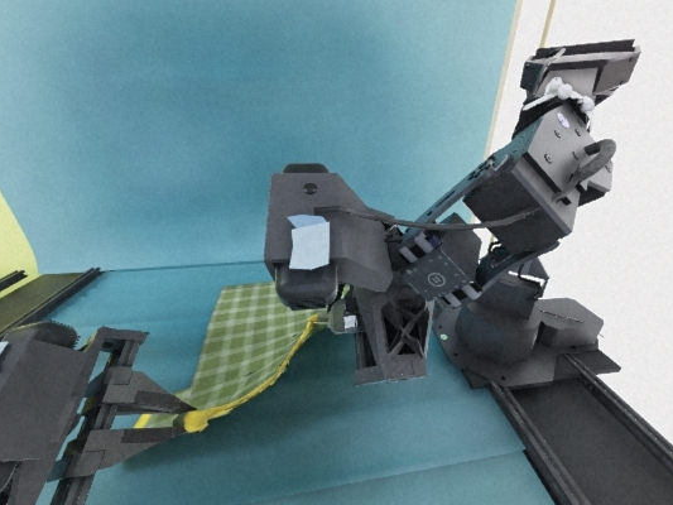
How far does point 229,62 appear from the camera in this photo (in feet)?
1.996

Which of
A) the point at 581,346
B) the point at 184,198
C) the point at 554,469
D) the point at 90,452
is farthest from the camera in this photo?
the point at 184,198

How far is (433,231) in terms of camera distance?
159mm

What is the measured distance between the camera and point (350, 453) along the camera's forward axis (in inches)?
13.48

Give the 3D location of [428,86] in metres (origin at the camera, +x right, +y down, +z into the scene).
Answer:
(0.232, -0.410, 0.634)

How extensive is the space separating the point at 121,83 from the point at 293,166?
0.705 metres

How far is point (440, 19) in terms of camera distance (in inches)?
22.73

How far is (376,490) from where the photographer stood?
0.306m

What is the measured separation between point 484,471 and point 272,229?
0.397 m

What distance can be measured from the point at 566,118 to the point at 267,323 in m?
0.550

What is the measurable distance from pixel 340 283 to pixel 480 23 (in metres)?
0.733

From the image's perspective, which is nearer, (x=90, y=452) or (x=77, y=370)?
(x=77, y=370)

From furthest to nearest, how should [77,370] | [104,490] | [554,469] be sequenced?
[104,490] → [554,469] → [77,370]

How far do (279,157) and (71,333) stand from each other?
591 millimetres

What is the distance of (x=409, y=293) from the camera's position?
201mm

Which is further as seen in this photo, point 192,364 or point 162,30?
point 162,30

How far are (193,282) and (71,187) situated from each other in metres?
0.356

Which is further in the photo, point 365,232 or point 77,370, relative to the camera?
point 77,370

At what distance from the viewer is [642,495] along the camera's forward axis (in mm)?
279

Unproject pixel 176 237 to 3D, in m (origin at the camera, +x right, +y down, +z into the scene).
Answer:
(-0.430, -0.040, 0.777)

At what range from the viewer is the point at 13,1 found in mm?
561

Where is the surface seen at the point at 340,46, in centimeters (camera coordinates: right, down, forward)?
(1.4, -46.4, 59.8)

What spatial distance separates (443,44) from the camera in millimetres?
598
